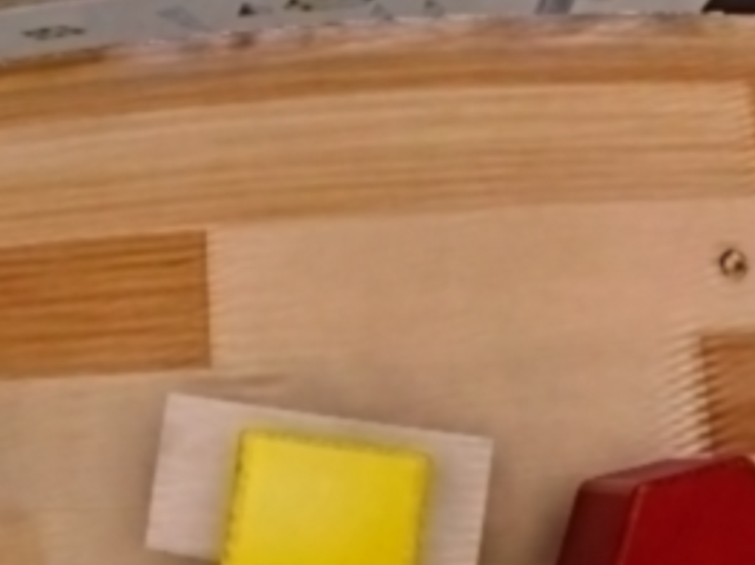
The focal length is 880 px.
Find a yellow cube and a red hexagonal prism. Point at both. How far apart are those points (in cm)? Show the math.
Yellow cube: pixel (305, 532), depth ≈ 12.6 cm
Red hexagonal prism: pixel (667, 546), depth ≈ 14.2 cm
Gap in the image plane ≈ 6.2 cm
Depth gap = 14.2 - 12.6 = 1.6 cm
Total distance = √(gap in the image plane² + depth gap²) = √(6.2² + 1.6²) = 6.4 cm
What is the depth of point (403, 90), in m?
0.199
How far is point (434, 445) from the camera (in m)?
0.157
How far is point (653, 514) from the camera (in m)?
0.143
